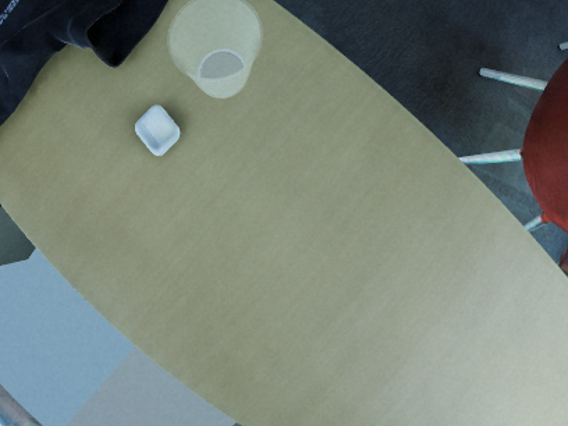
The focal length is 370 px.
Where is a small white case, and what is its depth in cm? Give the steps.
Pixel: (151, 123)
Edges: (143, 141), (171, 119)
Apparent span = √((171 - 143)² + (141 - 119)²) = 36 px
Real span ≈ 4.2 cm
Depth = focal length · real span / apparent span = 370 · 4.2 / 36 = 43.2 cm
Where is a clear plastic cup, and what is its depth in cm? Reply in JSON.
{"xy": [202, 36], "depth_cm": 40.8}
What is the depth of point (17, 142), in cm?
41.9
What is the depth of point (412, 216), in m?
0.451
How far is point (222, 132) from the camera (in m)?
0.443
